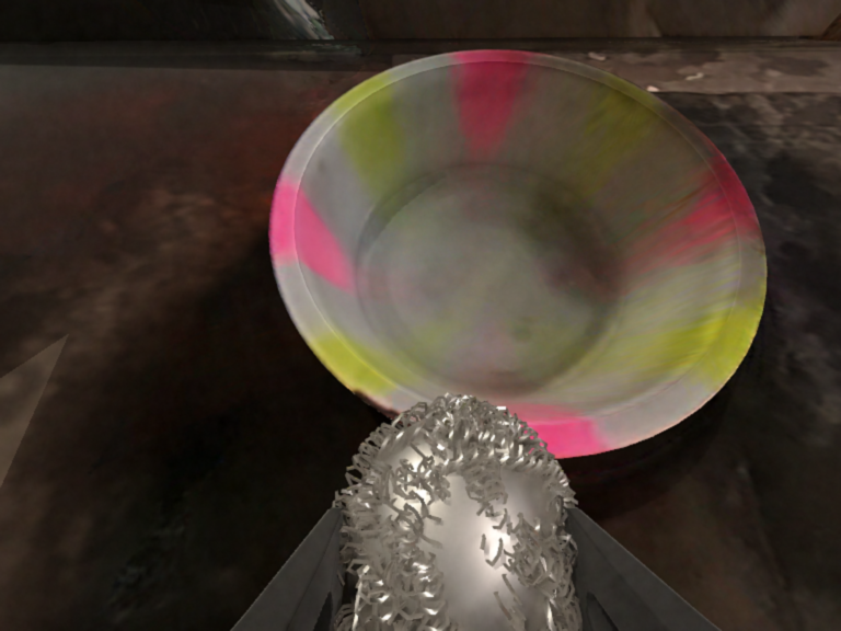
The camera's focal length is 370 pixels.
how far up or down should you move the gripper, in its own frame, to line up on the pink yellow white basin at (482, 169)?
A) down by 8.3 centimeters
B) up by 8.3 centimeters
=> B
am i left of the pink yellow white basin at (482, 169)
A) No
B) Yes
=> B
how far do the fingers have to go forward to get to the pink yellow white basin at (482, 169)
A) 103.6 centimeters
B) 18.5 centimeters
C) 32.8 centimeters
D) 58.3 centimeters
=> C
